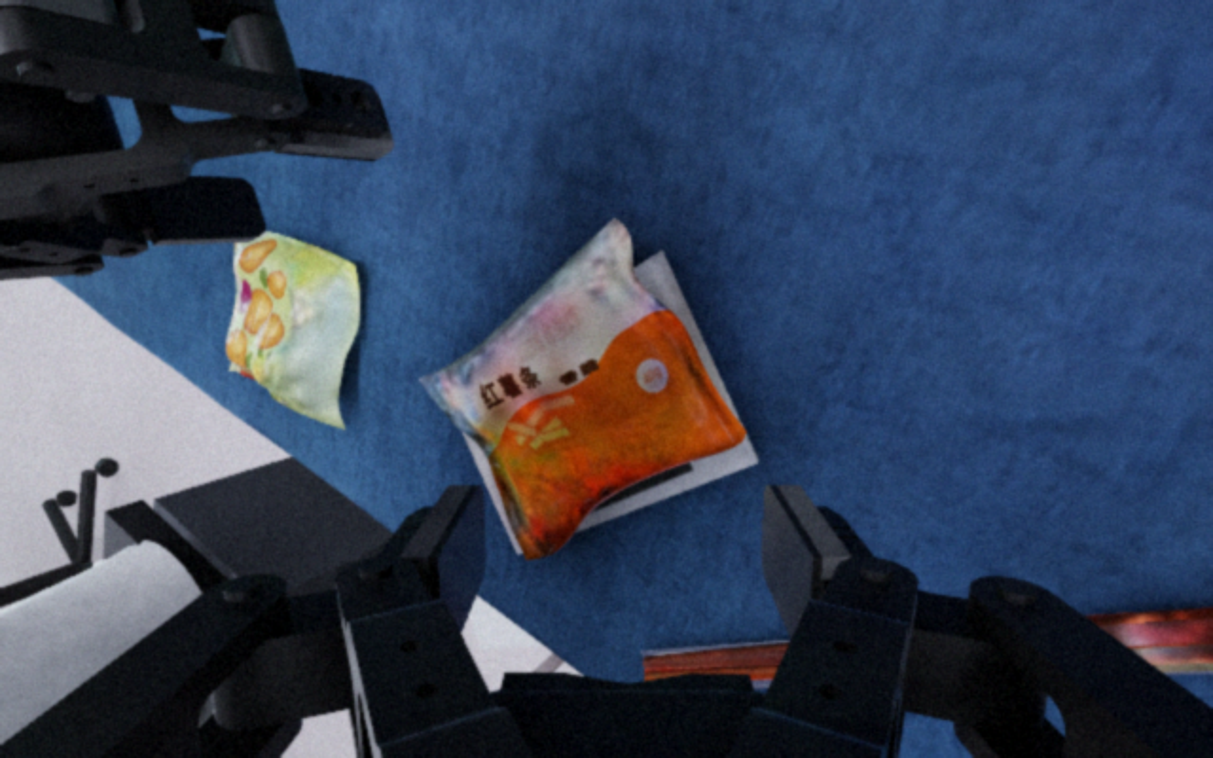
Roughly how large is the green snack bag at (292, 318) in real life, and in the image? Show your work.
Physical span ≈ 8.8 cm
Edge pixels: (280, 403), (303, 242)
Span in the image = √((303 - 280)² + (403 - 242)²) = 163 px
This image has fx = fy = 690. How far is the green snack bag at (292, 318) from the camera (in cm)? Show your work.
Depth = focal length × physical span / span in the image = 690 × 8.8 / 163 = 37.3 cm
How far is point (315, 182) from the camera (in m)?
0.369
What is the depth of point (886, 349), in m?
0.237
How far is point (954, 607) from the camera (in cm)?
10.8
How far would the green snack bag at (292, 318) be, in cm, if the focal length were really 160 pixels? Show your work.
Depth = focal length × physical span / span in the image = 160 × 8.8 / 163 = 8.6 cm
